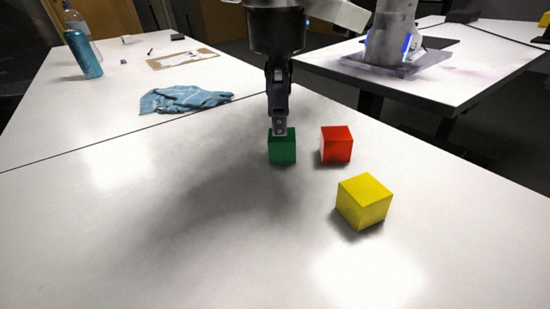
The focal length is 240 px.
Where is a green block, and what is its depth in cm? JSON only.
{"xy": [282, 148], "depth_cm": 41.7}
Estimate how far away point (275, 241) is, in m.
0.312
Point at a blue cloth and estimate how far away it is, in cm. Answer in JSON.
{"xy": [194, 100], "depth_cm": 64.7}
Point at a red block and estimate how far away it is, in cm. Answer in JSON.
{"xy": [335, 151], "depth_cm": 41.6}
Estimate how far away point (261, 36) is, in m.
0.292
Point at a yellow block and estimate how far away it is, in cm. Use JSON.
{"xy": [355, 198], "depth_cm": 29.9}
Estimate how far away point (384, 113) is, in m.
2.058
